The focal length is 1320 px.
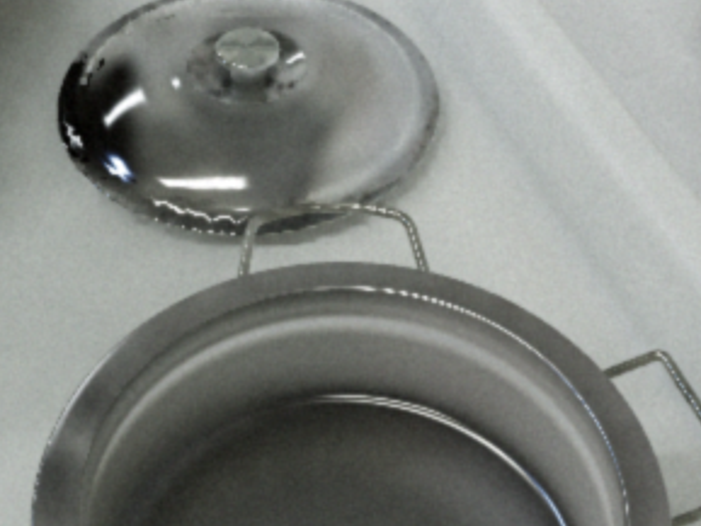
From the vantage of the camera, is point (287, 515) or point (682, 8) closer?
point (287, 515)

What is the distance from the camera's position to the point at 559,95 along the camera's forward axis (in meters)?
0.298

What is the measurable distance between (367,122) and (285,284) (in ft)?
0.290

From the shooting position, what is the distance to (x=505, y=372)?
0.232 metres

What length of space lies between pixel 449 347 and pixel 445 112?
0.348 feet

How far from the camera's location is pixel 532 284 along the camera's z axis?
0.291m

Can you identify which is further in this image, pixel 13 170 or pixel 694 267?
pixel 13 170

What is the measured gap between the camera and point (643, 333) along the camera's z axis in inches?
10.90

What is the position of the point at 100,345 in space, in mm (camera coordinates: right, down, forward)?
(-53, 17, 276)

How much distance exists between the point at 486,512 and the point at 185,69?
137mm

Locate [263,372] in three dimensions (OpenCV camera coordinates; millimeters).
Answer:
(-16, 20, 243)

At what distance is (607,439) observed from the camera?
0.693ft

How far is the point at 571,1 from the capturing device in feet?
1.217

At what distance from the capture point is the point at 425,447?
0.245m

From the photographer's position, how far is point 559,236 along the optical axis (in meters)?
0.299

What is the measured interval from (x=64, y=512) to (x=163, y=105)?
0.134 metres

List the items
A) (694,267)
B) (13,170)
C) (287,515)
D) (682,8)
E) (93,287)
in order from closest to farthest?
(287,515)
(694,267)
(93,287)
(13,170)
(682,8)

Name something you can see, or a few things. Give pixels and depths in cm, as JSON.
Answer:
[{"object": "metal pot", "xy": [447, 471], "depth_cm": 24.1}, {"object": "pot lid", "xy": [224, 141], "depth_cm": 30.2}]
